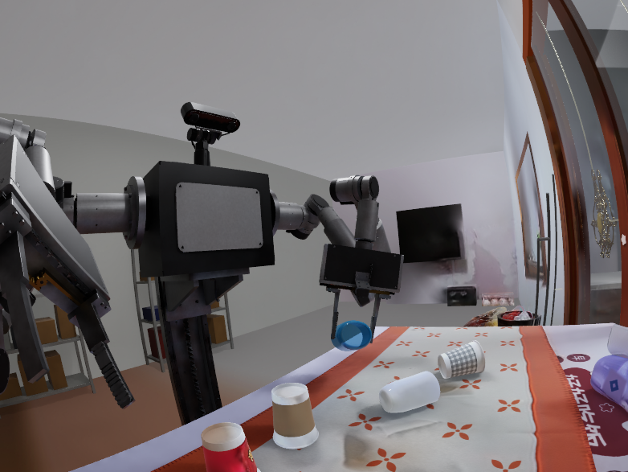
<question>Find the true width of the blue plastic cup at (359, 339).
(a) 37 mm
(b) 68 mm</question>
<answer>(b) 68 mm</answer>
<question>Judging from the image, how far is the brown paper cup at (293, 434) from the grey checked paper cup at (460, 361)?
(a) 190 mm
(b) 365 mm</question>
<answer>(b) 365 mm</answer>
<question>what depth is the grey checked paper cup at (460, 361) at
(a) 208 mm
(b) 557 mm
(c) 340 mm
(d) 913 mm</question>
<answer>(b) 557 mm</answer>
